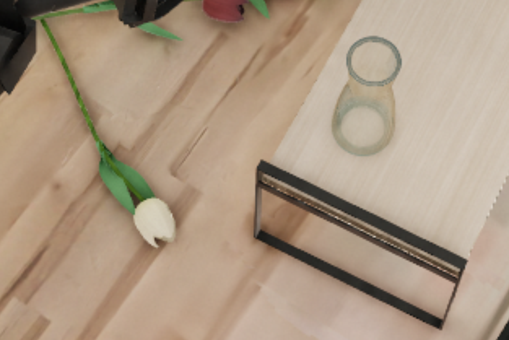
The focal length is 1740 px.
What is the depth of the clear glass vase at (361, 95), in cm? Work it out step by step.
Physical span ≈ 4.8 cm
Endpoints: (340, 93), (394, 98)
Span in the image = √((394 - 340)² + (98 - 93)²) = 54 px
Distance = focal length × physical span / span in the image = 1740 × 4.8 / 54 = 154.7 cm
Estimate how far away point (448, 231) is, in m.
1.555
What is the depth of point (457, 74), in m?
1.631
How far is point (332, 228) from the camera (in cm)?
170.3
